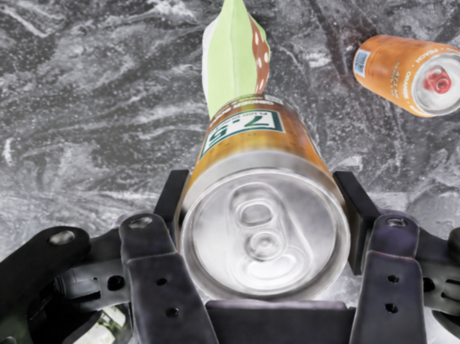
The hand-frame displacement from the fingertips to the orange can seen at (387, 63) is 0.132 meters right, 0.020 meters up and 0.232 meters forward.
Only counting the approach direction, the green snack bag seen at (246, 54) is forward of the fingertip plane by 0.176 meters.
Seen from the wrist camera, the green snack bag sits off the gripper axis vertically, at 0.035 meters up.
